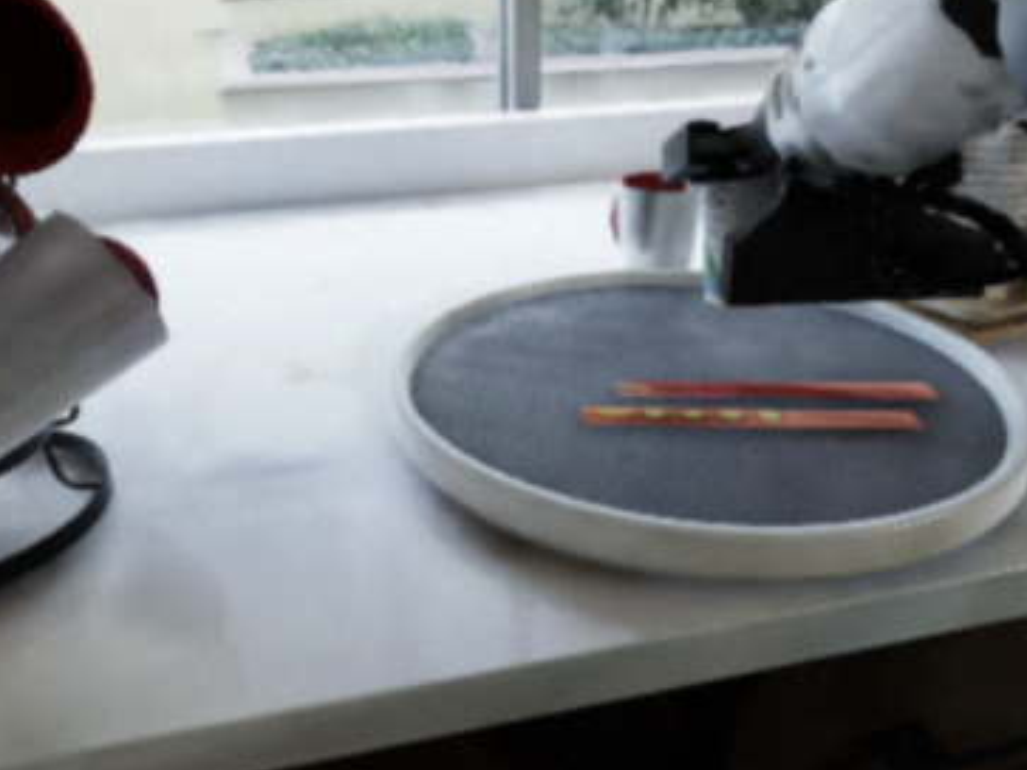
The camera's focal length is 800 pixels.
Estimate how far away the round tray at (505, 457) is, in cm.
52.0
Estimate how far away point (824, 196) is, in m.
0.417
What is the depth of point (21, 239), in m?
0.400
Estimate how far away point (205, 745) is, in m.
0.367
